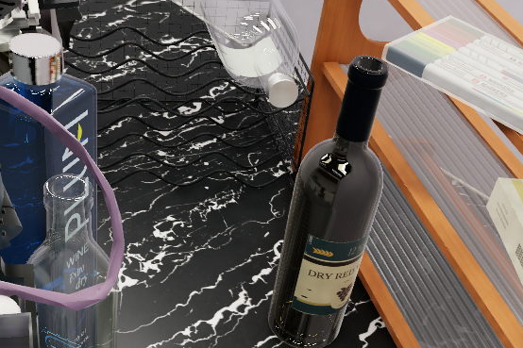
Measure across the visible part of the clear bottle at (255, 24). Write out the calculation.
Actual size ≈ 8.7 cm
Endpoints: (215, 47), (283, 9)
Size in pixels = √((283 − 215)² + (47 − 9)²) = 78 px
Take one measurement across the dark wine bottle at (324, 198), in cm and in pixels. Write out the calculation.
Actual size ≈ 7.3 cm
Endpoints: (293, 189), (375, 214)
Size in pixels = √((375 − 293)² + (214 − 189)²) = 86 px
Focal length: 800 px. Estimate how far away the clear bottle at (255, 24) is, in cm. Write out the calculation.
Depth = focal length × actual size ÷ size in pixels = 800 × 8.7 ÷ 78 = 89.2 cm
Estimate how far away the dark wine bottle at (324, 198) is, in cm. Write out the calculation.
Depth = focal length × actual size ÷ size in pixels = 800 × 7.3 ÷ 86 = 67.9 cm
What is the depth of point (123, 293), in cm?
79.5
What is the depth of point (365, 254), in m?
0.87
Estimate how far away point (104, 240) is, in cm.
84.7
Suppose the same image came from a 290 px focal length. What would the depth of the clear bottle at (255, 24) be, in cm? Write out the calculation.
Depth = focal length × actual size ÷ size in pixels = 290 × 8.7 ÷ 78 = 32.3 cm
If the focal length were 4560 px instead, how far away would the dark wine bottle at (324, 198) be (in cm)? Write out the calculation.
Depth = focal length × actual size ÷ size in pixels = 4560 × 7.3 ÷ 86 = 387.1 cm
